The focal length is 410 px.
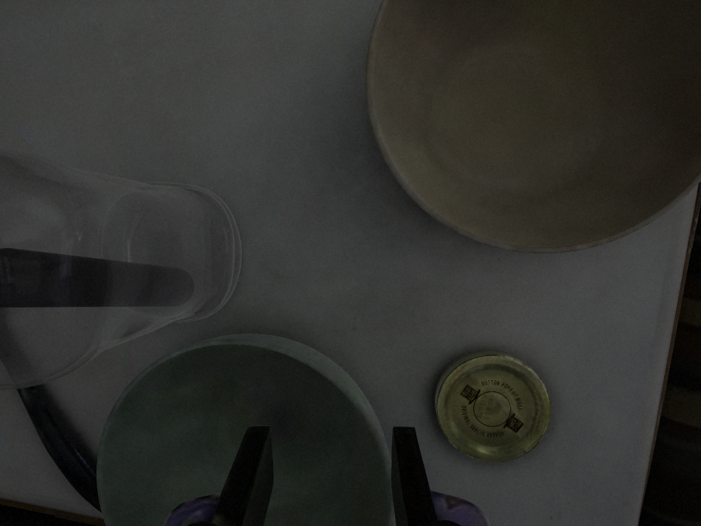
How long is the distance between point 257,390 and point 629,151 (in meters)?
0.249

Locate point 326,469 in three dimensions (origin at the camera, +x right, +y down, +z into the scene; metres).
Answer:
(-0.015, 0.131, 0.263)

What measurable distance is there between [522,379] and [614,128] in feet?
0.475

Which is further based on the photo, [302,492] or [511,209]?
[302,492]

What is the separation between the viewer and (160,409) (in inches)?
9.36

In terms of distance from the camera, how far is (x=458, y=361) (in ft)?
0.813

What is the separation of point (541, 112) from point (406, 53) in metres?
0.086

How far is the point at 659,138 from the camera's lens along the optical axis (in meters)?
0.194

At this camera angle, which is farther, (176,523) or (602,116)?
(602,116)

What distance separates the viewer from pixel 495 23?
0.226 metres

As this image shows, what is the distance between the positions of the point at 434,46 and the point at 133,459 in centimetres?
27.8

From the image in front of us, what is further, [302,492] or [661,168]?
[302,492]

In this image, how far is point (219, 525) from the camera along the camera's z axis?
0.299 feet

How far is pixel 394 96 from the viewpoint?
213 millimetres

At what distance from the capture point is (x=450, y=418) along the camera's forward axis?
9.71 inches

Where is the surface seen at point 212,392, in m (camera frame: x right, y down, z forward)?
(-0.088, 0.083, 0.264)

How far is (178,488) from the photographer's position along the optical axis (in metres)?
0.246
